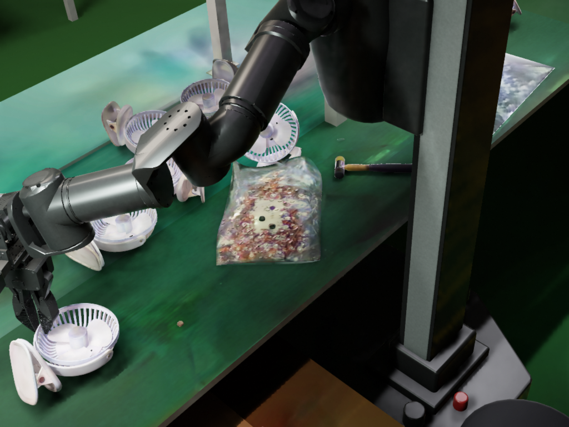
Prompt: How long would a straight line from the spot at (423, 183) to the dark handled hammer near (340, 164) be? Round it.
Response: The distance is about 33 cm.

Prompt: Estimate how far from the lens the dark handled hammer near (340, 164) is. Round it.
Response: I'd estimate 176 cm.

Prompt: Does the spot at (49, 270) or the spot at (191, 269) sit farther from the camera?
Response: The spot at (191, 269) is further.

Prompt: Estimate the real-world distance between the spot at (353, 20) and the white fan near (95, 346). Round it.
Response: 75 cm

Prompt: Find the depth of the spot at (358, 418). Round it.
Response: I'd say 145 cm.

